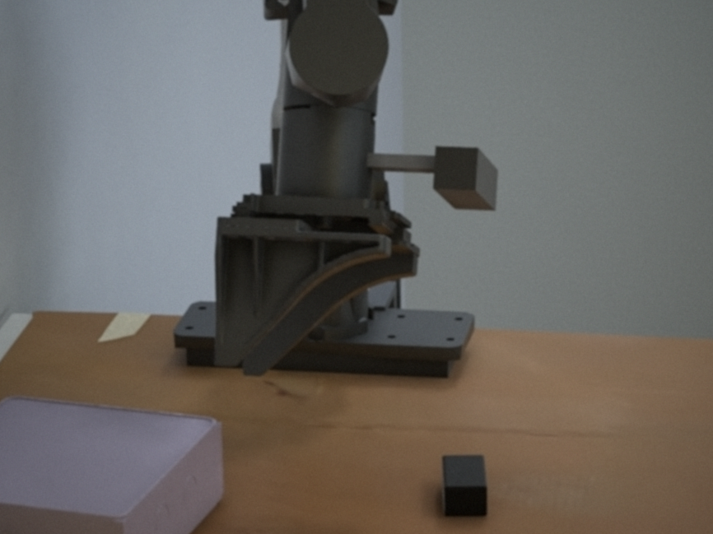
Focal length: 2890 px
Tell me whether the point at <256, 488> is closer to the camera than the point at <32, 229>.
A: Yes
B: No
A

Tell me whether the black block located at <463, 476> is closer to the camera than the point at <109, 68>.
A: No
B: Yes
B

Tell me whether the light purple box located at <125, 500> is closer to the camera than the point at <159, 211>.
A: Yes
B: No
A

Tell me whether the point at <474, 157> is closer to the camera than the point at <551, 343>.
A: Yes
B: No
A

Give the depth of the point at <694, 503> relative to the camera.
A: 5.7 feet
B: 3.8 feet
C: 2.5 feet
A

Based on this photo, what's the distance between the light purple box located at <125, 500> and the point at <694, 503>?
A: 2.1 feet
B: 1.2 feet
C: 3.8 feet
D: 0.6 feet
B

